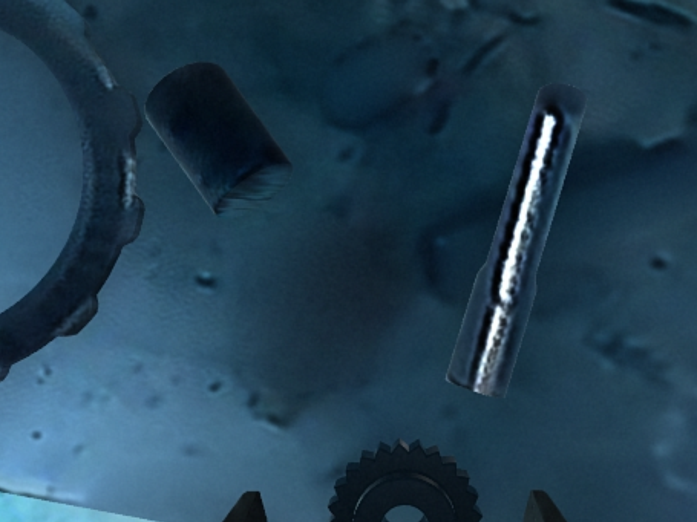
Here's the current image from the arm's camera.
**Question:** The small dark cylinder seen at 227,144 is how far from the camera? Answer in centimetres. Return JSON.
**Answer:** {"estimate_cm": 12.5}

**Question:** width of the small dark cylinder seen at 227,144? Answer in centimetres. Return JSON.
**Answer:** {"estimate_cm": 2.3}

**Question:** Looking at this photo, what's the depth of the toothed ring seen at 58,40? Answer in centimetres. Return JSON.
**Answer:** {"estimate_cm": 14.5}

